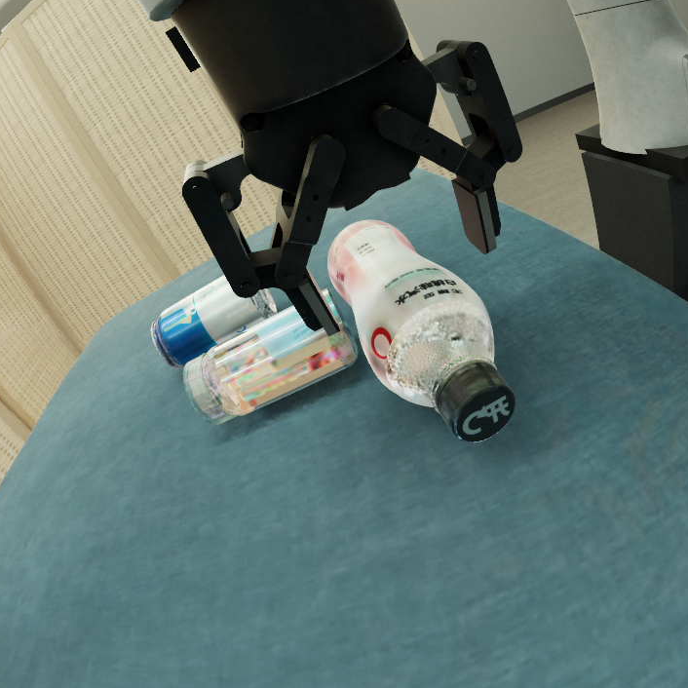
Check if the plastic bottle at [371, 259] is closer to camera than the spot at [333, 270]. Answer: Yes.
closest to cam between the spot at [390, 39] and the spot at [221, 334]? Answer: The spot at [390, 39].
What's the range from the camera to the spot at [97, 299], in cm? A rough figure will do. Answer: 115 centimeters.
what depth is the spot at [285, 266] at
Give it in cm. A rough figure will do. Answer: 17 centimeters.
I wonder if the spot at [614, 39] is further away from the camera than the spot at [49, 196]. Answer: No.
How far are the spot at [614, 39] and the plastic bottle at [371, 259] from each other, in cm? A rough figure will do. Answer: 32 centimeters.
